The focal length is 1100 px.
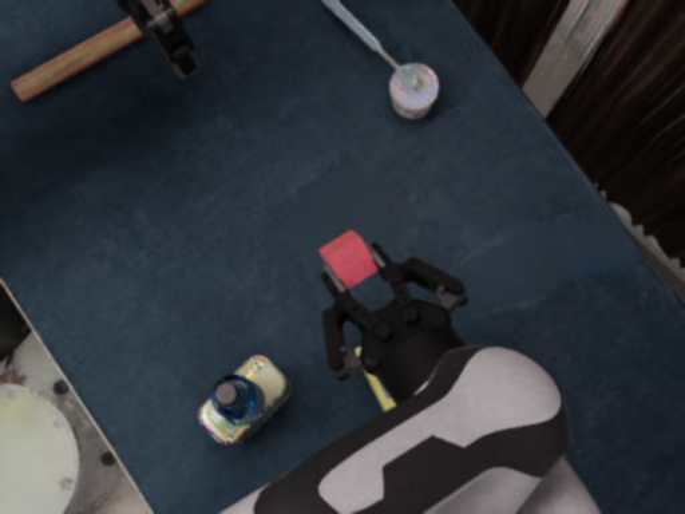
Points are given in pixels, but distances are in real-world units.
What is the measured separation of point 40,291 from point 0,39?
0.30 meters

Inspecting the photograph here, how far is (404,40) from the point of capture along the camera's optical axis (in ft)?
4.08

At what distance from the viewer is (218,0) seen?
125.7cm

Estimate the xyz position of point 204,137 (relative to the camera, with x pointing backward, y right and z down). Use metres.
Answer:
(-1.230, -0.155, -0.134)

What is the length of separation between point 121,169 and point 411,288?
34.9 cm

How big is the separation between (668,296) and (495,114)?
0.900 feet

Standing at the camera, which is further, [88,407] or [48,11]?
[48,11]

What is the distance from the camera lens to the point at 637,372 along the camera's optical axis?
1.18 metres

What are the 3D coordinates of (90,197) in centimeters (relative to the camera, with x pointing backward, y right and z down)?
(-122.0, -28.0, -6.6)

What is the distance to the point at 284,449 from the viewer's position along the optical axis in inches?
46.10

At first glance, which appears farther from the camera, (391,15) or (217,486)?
(391,15)

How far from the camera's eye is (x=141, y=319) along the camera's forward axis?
3.926ft

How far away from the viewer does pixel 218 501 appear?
1163mm

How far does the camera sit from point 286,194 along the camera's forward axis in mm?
1217

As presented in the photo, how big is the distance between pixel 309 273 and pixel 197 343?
0.470ft

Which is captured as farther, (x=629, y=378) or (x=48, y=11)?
(x=48, y=11)

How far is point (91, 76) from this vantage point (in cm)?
124.4
